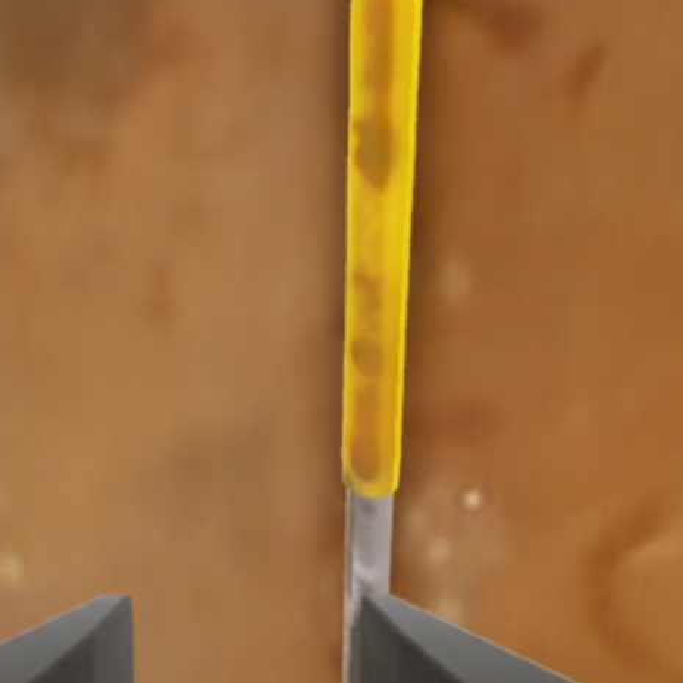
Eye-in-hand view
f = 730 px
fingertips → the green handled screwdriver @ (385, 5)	7.7 cm
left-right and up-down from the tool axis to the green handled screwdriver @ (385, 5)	1.8 cm to the right, 6.7 cm up
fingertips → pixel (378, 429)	5.4 cm
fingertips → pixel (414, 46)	7.5 cm
